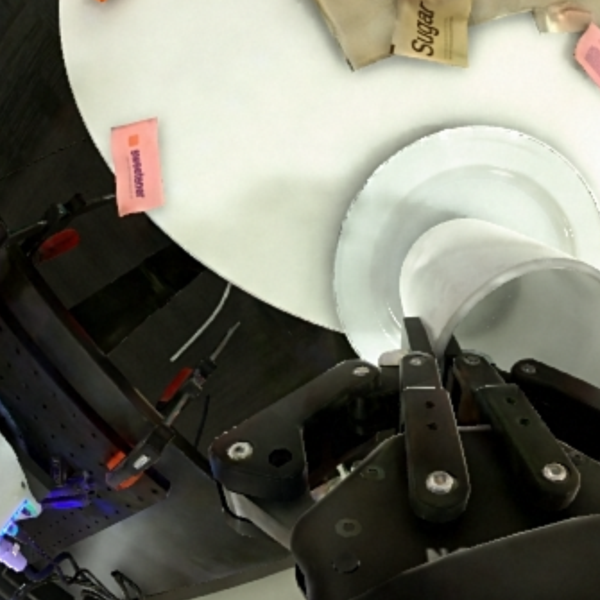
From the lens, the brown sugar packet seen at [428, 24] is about 19 cm away.
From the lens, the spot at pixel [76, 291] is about 115 cm away.
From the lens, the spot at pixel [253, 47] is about 22 cm away.
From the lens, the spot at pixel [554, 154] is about 20 cm away.
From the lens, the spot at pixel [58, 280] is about 115 cm away.
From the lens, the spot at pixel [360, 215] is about 23 cm away.
